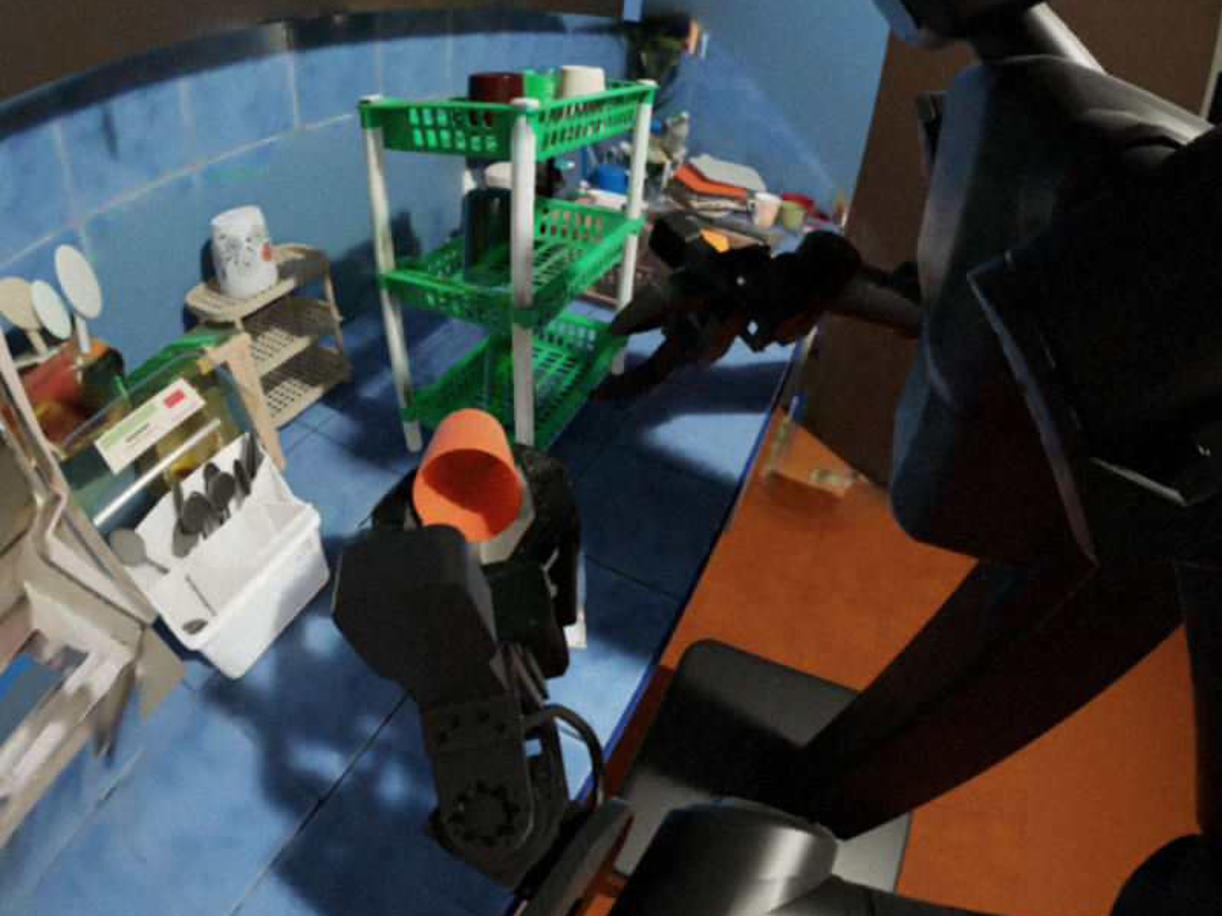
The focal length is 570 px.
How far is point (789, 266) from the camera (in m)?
0.569
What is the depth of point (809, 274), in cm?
56.6
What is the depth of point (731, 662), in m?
1.166
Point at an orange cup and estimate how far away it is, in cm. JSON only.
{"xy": [462, 470], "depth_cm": 42.5}
